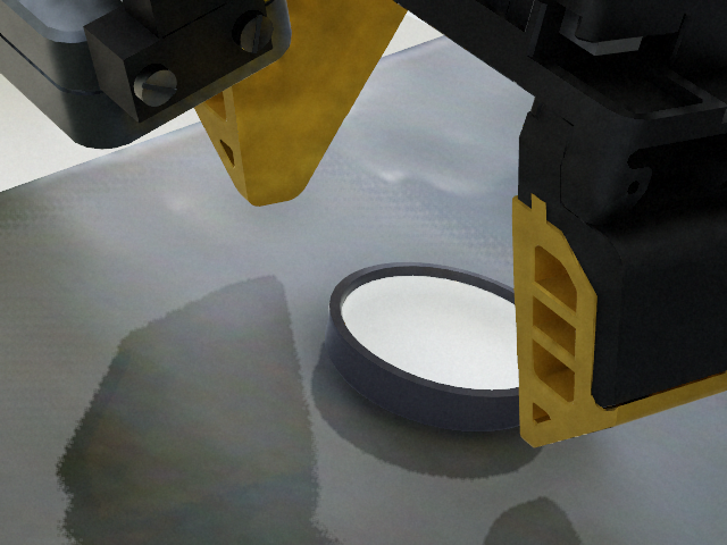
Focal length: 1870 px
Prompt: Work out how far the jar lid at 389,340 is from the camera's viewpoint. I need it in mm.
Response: 382 mm

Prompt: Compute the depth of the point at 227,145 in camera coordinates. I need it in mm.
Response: 401 mm

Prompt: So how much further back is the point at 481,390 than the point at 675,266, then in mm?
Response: 60 mm

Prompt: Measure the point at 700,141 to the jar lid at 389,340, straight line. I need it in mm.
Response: 95 mm

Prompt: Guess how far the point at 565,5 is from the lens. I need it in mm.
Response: 288 mm

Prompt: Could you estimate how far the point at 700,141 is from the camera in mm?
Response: 309 mm

